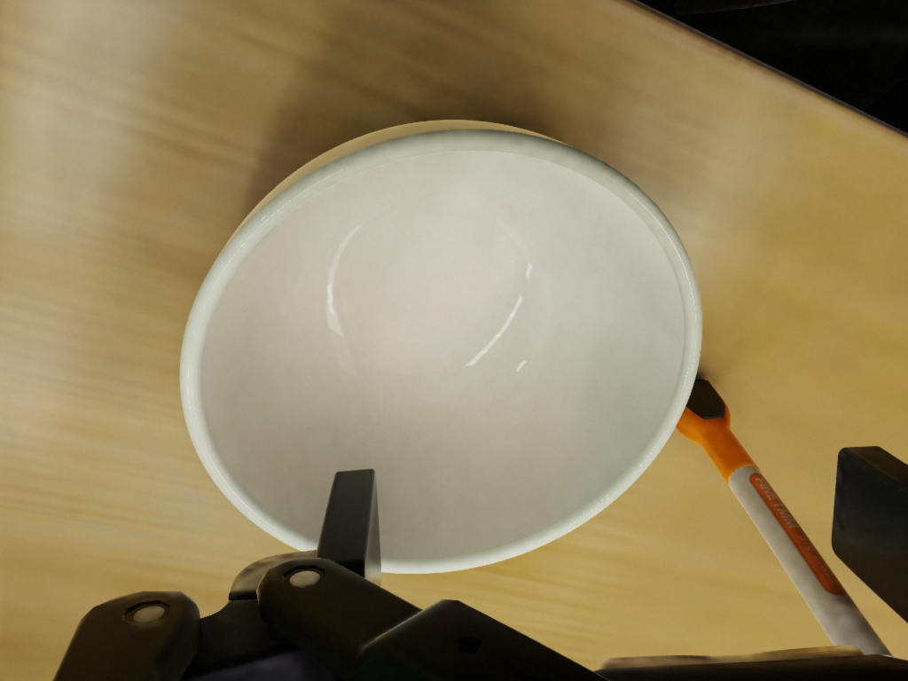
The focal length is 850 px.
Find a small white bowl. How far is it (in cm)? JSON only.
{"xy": [544, 274], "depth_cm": 25.6}
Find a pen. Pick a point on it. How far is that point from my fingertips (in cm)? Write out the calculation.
Where the fingertips would meet: at (594, 477), depth ≈ 17.0 cm
Pen: at (800, 570), depth ≈ 23.0 cm
Forward = object depth - fingertip depth = 23.0 - 17.0 = 6.0 cm
Right of the fingertips ≈ 6.5 cm
Down from the fingertips ≈ 3.5 cm
Total distance = √(forward² + right² + down²) = √(6.0² + 6.5² + 3.5²) = 9.5 cm
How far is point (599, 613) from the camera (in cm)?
36.5
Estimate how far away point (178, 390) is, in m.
0.268
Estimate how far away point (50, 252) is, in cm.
23.7
